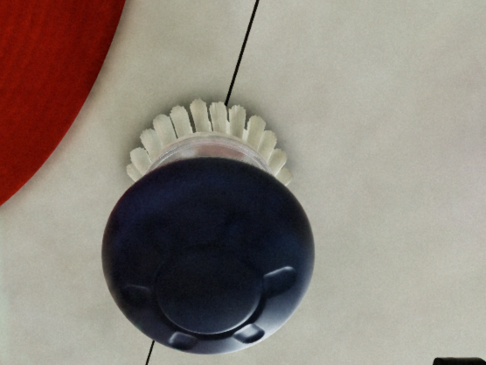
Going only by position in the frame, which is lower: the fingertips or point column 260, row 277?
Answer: the fingertips
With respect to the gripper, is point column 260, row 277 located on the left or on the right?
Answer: right
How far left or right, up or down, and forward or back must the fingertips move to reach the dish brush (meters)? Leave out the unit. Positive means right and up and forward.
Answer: (+0.010, +0.015, +0.007)
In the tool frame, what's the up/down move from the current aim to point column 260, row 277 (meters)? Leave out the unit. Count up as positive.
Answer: +0.011
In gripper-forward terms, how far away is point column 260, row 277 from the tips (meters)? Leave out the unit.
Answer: 0.007
